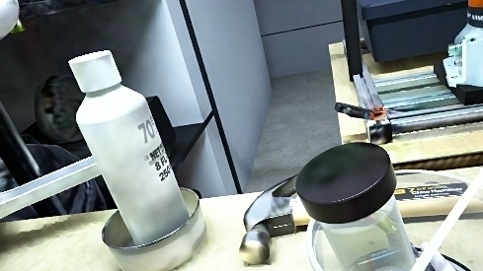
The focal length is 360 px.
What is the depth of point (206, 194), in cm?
175.1
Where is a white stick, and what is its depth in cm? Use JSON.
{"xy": [481, 176], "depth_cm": 22.7}
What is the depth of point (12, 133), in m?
0.631
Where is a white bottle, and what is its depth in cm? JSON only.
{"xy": [138, 186], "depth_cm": 27.3}
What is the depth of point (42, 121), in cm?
99.2
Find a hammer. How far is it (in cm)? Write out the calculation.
Pixel: (278, 203)
Edges: (254, 199), (285, 234)
Size in pixels = √((285 − 254)² + (234 − 199)²) = 47 px
Physical size ≈ 4.4 cm
Depth = focal length × physical size ÷ size in pixels = 360 × 4.4 ÷ 47 = 33.7 cm
